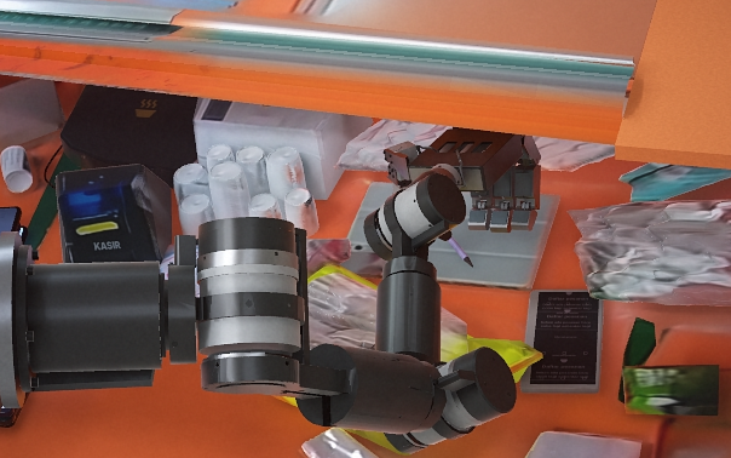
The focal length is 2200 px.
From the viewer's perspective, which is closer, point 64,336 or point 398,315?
point 64,336

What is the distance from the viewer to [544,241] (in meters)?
2.854

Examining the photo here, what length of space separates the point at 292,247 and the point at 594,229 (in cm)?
79.1

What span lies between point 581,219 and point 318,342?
0.386 m

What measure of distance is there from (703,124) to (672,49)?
14.3 cm

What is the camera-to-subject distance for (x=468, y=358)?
228.2 centimetres

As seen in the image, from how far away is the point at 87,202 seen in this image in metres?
2.877

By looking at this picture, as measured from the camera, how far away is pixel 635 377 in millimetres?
2640

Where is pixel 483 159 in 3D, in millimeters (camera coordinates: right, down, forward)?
(143, -84, 2663)

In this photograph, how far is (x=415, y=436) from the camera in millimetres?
2320

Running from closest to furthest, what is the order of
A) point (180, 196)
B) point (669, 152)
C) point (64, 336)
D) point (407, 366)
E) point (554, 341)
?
point (64, 336), point (407, 366), point (669, 152), point (554, 341), point (180, 196)

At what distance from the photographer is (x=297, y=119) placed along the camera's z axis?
2924 millimetres

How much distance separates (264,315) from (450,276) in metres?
0.805

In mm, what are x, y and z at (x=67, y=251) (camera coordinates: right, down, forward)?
(-389, 29, 2862)

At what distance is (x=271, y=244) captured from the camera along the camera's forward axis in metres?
2.067

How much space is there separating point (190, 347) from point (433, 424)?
0.331m

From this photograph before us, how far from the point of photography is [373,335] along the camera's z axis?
2692 millimetres

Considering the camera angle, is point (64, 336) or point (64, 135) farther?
point (64, 135)

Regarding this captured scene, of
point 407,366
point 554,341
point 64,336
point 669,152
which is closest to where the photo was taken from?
point 64,336

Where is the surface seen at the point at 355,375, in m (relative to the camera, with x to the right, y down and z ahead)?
(-0.010, 0.143, 2.148)

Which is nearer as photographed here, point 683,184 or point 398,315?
point 398,315

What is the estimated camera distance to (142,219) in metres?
2.865

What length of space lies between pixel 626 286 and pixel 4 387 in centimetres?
95.2
